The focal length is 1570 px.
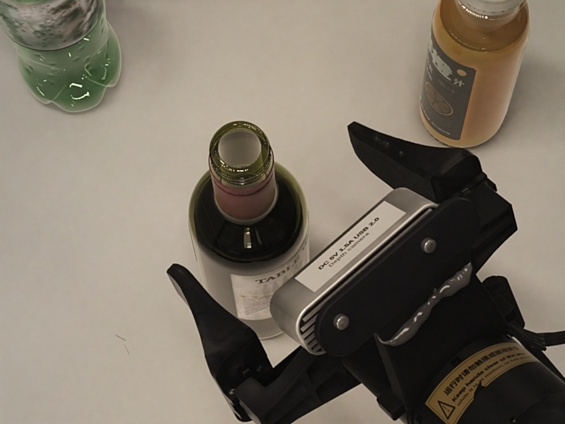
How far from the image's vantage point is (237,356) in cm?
66.0

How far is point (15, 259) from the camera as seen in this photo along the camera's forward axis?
37.09 inches

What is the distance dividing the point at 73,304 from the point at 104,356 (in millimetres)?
37

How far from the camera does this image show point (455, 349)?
62.6 cm

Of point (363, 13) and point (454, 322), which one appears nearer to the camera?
point (454, 322)

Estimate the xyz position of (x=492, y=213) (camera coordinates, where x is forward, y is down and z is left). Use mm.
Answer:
(683, 1, -91)

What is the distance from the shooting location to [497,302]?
0.644m

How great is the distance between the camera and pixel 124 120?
3.183 ft

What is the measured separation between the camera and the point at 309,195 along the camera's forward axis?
952 mm

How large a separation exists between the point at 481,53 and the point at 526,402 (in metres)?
0.275

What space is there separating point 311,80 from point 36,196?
18.4 centimetres

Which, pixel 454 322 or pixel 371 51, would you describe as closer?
pixel 454 322

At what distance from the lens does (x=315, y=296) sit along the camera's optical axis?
0.585 m

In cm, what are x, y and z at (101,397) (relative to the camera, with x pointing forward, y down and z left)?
(91.4, 10.8, 10.6)

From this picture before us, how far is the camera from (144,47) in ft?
3.235

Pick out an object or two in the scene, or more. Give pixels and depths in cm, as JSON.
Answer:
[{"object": "orange juice bottle", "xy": [453, 83], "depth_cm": 87.0}]

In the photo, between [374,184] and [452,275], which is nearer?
[452,275]

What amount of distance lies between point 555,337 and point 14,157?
40.8cm
